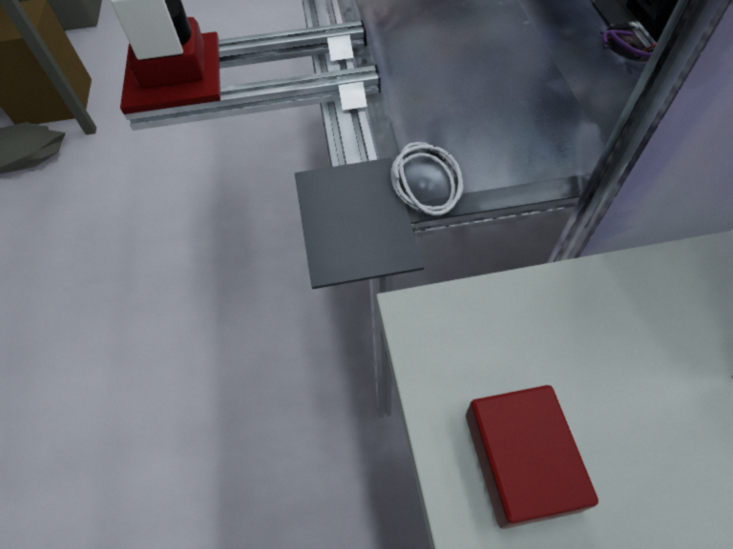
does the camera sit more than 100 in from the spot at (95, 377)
No
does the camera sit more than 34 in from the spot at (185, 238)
Yes
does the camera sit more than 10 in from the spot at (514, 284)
Yes
